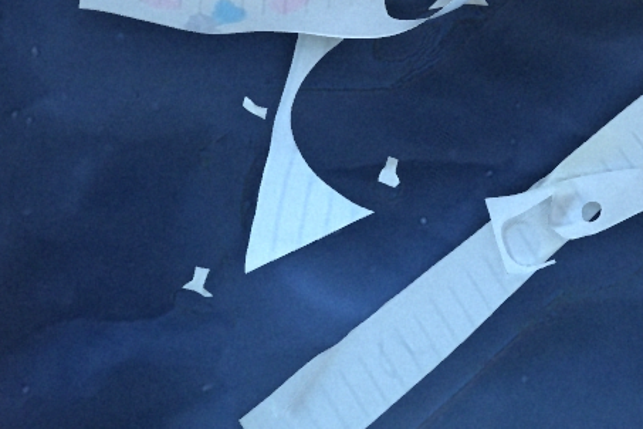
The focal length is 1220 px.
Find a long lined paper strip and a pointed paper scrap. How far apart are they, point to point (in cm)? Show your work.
Long lined paper strip: pixel (443, 299), depth ~ 41.4 cm
Pointed paper scrap: pixel (629, 195), depth ~ 42.3 cm
Gap in the image plane ~ 7.4 cm
Depth gap = 42.3 - 41.4 = 0.9 cm
Straight-line distance = sqrt(gap in the image plane**2 + depth gap**2) = sqrt(7.4**2 + 0.9**2) = 7.5 cm
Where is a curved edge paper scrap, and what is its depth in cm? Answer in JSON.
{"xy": [293, 199], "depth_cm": 42.3}
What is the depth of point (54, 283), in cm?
41.0
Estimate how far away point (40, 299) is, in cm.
40.8
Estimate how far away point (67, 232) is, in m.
0.417
